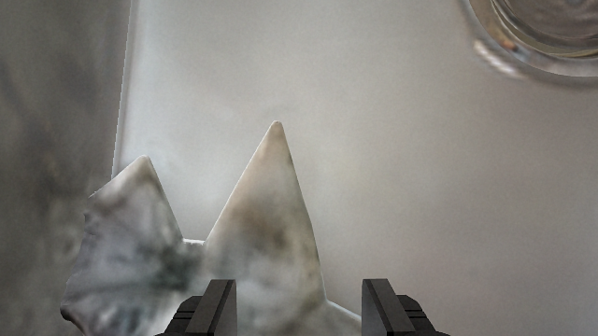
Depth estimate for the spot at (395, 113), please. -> Approximately 9.4 inches
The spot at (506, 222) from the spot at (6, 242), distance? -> Approximately 8.3 inches
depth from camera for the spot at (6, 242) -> Approximately 7.6 inches
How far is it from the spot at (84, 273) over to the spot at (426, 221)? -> Approximately 6.5 inches
